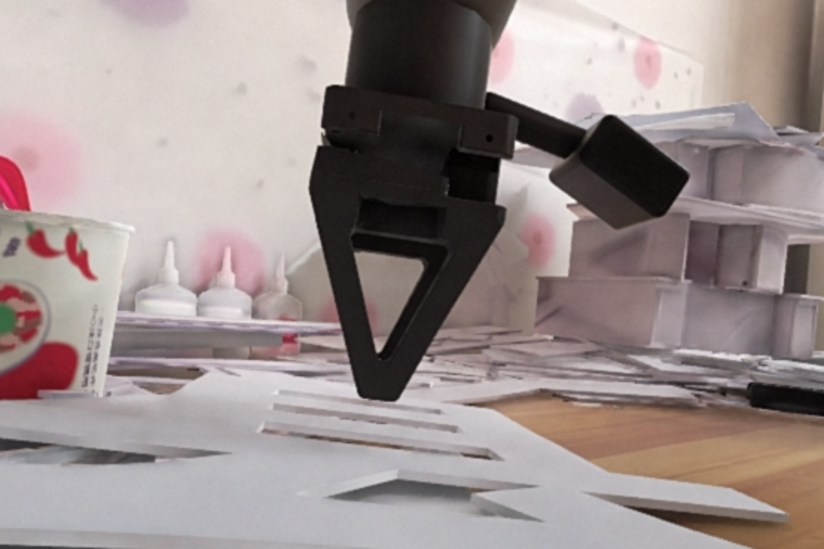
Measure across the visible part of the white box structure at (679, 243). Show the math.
Physical size ≈ 6.1 cm
Opposite edges: (676, 279), (682, 213)
Size in pixels = √((682 − 676)² + (279 − 213)²) = 66 px
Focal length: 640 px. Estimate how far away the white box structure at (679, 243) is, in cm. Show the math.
Depth = focal length × physical size / size in pixels = 640 × 6.1 / 66 = 59.2 cm
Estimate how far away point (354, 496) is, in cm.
19.1
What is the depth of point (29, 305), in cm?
26.1
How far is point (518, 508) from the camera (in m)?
0.172
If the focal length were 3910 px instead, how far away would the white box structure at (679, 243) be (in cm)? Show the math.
Depth = focal length × physical size / size in pixels = 3910 × 6.1 / 66 = 361.4 cm
